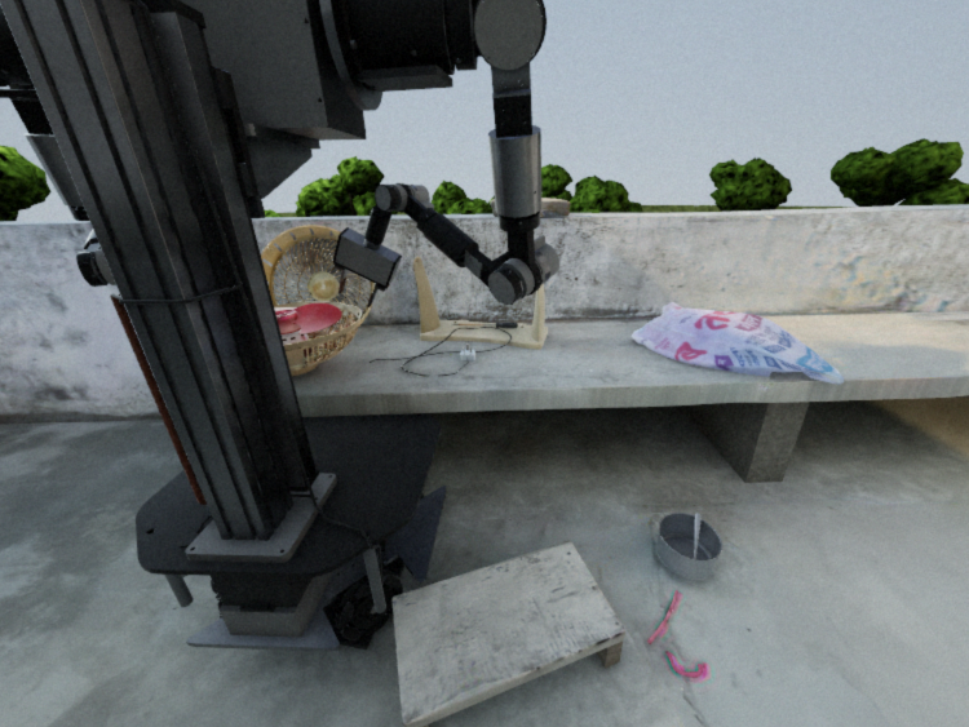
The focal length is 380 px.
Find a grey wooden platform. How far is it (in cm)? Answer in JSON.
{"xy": [536, 606], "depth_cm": 75.6}
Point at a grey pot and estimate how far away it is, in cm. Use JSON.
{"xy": [677, 528], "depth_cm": 100.8}
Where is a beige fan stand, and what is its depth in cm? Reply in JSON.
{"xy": [429, 323], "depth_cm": 131.1}
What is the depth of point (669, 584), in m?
0.897
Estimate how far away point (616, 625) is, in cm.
72.0
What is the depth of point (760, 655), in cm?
76.0
